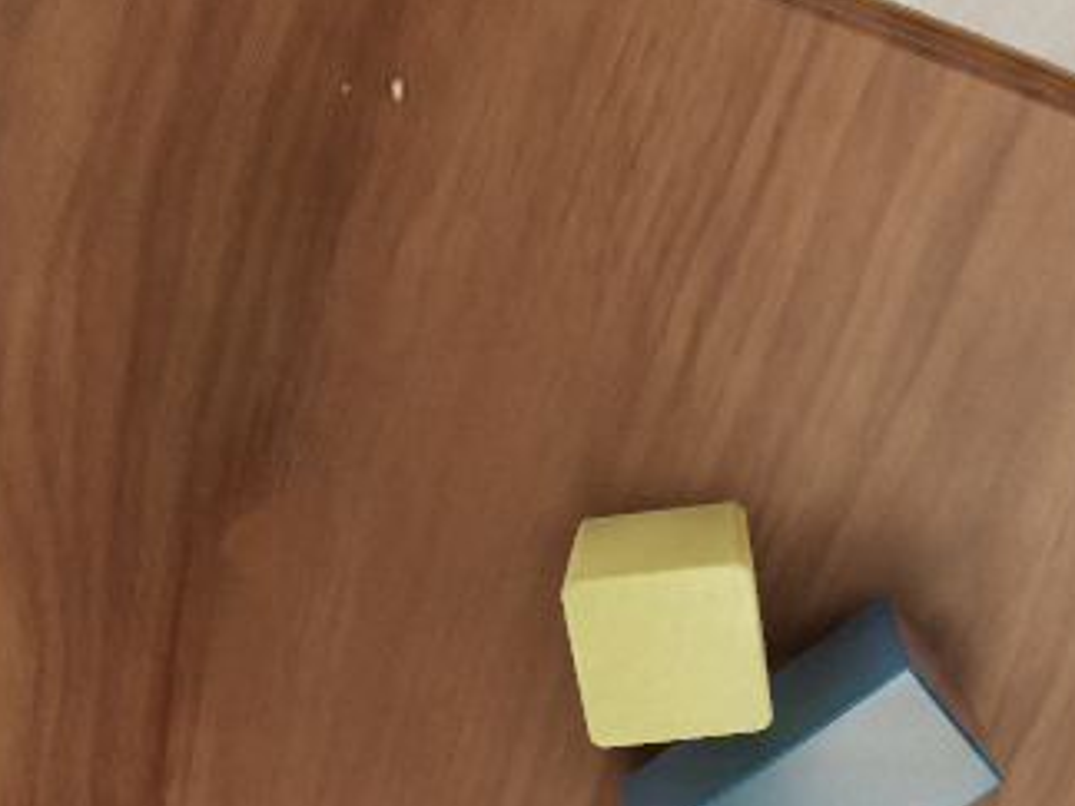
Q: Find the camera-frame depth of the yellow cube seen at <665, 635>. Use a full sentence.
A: The depth of the yellow cube seen at <665, 635> is 196 mm.
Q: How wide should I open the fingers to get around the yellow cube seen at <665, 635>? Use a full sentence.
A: Edge to edge, the yellow cube seen at <665, 635> spans 29 mm.
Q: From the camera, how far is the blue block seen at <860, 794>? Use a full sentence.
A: Seen from the camera, the blue block seen at <860, 794> lies at a depth of 203 mm.
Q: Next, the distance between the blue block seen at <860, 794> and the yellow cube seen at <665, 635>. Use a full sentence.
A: The straight-line distance between the blue block seen at <860, 794> and the yellow cube seen at <665, 635> is 43 mm.
